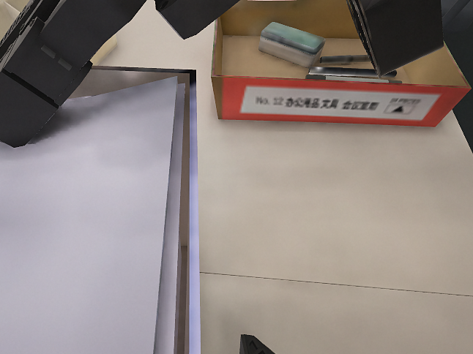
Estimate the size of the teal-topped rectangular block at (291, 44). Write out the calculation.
Real span ~ 10.4 cm
Opposite edges: (260, 34), (320, 54)
Span in pixels = sqrt((320 - 260)**2 + (54 - 34)**2) = 63 px
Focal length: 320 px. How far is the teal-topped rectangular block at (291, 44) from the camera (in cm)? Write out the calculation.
Depth = focal length * real span / span in pixels = 320 * 10.4 / 63 = 52.8 cm
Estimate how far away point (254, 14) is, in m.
0.55
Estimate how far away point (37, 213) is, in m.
0.12
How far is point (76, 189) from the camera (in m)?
0.13
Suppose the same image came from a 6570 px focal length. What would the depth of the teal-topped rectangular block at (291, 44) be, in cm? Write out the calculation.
Depth = focal length * real span / span in pixels = 6570 * 10.4 / 63 = 1084.6 cm
